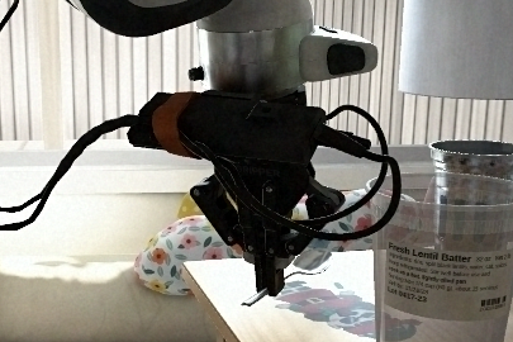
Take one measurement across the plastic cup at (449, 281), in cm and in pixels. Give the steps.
Actual size ≈ 9.6 cm
Opposite edges: (373, 263), (512, 296)
Size in pixels = sqrt((512 - 373)^2 + (296 - 263)^2) = 143 px
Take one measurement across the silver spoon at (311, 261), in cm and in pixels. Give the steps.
Actual size ≈ 3.9 cm
Opposite edges: (292, 265), (332, 258)
Size in pixels = sqrt((332 - 292)^2 + (265 - 258)^2) = 41 px
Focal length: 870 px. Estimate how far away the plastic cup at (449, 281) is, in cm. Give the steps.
Distance = focal length * actual size / size in pixels = 870 * 9.6 / 143 = 58.4 cm
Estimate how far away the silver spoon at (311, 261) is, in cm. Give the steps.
Distance = focal length * actual size / size in pixels = 870 * 3.9 / 41 = 82.8 cm
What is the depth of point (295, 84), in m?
0.64
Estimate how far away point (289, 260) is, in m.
0.72
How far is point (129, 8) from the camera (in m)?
0.57
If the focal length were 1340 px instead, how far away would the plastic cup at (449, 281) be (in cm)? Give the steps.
Distance = focal length * actual size / size in pixels = 1340 * 9.6 / 143 = 90.0 cm
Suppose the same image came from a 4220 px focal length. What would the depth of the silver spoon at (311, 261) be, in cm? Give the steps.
Distance = focal length * actual size / size in pixels = 4220 * 3.9 / 41 = 401.4 cm
